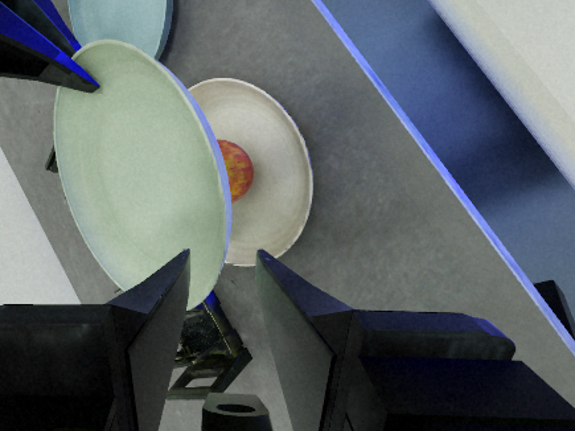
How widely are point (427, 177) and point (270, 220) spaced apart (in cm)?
14.2

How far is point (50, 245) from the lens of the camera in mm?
654

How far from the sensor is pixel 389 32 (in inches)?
35.62

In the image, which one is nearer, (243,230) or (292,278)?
(292,278)

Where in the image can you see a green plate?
[148,147]

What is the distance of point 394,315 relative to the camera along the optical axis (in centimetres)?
6.5

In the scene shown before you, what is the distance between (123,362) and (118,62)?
197mm

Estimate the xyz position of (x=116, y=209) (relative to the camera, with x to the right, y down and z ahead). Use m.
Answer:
(-0.156, -0.006, 0.248)

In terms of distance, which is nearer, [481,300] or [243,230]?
[481,300]

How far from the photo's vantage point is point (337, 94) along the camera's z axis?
271 mm

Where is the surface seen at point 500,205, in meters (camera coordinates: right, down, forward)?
(0.498, -0.031, 0.946)

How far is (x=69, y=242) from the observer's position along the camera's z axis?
1.947 ft

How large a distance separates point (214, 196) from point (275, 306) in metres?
0.10

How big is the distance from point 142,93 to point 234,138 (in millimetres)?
137

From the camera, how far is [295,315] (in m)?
0.09

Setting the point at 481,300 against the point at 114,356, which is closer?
the point at 114,356

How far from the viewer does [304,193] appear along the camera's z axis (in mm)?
301

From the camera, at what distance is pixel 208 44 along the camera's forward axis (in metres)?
0.30
